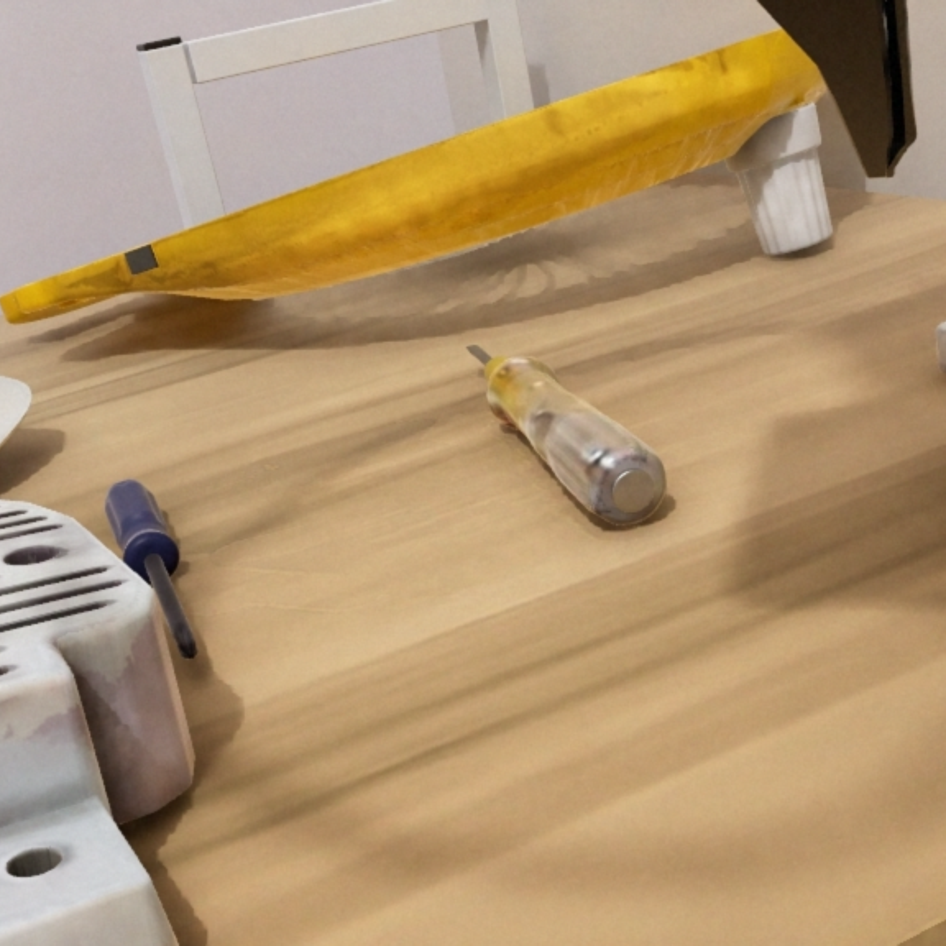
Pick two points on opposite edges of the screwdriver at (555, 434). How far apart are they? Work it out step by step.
Actual size ≈ 1.4 cm
Opposite edges: (540, 454), (584, 399)
Apparent size = √((584 - 540)² + (454 - 399)²) = 70 px
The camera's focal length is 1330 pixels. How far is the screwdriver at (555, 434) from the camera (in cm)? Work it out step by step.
Depth = focal length · actual size / apparent size = 1330 · 1.4 / 70 = 26.6 cm
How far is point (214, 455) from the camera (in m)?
0.32
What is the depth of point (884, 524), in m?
0.22
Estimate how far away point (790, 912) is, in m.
0.14
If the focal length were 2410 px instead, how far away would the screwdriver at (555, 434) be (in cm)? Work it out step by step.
Depth = focal length · actual size / apparent size = 2410 · 1.4 / 70 = 48.2 cm
